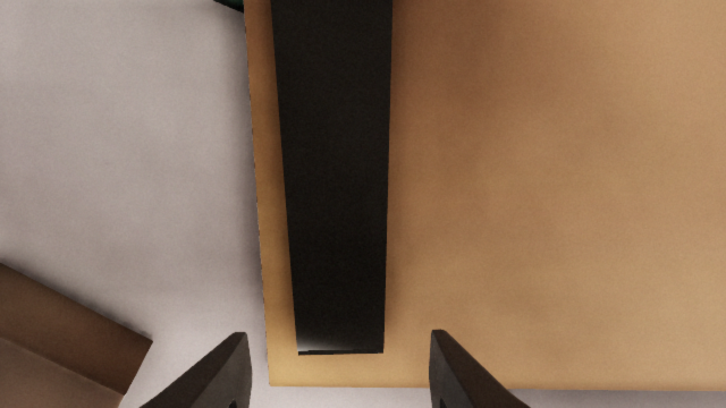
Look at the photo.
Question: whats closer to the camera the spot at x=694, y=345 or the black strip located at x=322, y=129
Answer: The black strip located at x=322, y=129

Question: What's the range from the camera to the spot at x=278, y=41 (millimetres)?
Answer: Approximately 102 millimetres

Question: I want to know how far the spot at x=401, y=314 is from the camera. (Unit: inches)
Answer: Approximately 5.5 inches

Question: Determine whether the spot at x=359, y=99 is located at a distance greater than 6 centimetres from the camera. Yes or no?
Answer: Yes

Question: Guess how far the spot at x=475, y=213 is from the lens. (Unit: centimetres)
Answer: Approximately 12.5 centimetres

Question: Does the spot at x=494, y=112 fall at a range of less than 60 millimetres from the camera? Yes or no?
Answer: No

